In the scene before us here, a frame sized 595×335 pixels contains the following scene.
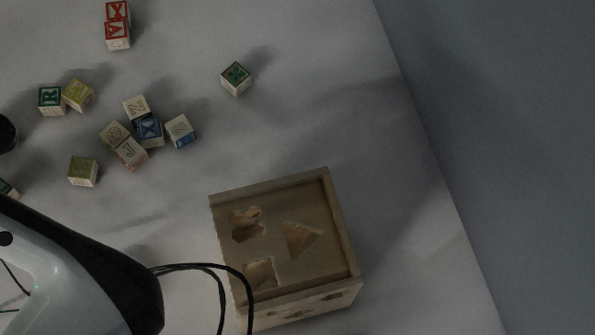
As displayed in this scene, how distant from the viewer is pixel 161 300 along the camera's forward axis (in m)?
0.570

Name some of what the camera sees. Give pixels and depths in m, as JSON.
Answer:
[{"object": "pale letter block", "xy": [136, 109], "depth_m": 0.977}, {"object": "wooden shape sorter box", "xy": [306, 264], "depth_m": 0.809}, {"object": "yellow letter block", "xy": [79, 93], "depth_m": 0.982}]

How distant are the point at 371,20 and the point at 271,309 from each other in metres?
0.483

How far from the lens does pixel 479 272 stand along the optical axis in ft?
3.114

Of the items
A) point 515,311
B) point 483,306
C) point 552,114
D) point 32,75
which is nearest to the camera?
point 552,114

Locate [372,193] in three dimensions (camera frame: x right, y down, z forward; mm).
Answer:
(100, 35, 981)

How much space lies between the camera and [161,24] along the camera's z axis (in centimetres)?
106.0

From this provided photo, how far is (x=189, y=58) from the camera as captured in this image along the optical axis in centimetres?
104.2

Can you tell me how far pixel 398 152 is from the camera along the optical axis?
39.53 inches

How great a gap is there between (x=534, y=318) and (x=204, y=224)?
0.416 m

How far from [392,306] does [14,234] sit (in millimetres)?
538

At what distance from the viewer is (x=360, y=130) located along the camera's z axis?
3.325 feet

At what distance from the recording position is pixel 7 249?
51.9 centimetres

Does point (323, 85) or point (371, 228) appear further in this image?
point (323, 85)

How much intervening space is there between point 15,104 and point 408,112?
1.789 feet

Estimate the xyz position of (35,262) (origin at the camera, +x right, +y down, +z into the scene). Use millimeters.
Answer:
(-191, 69, 528)

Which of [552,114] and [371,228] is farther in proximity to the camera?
[371,228]

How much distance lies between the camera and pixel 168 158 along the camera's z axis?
987mm
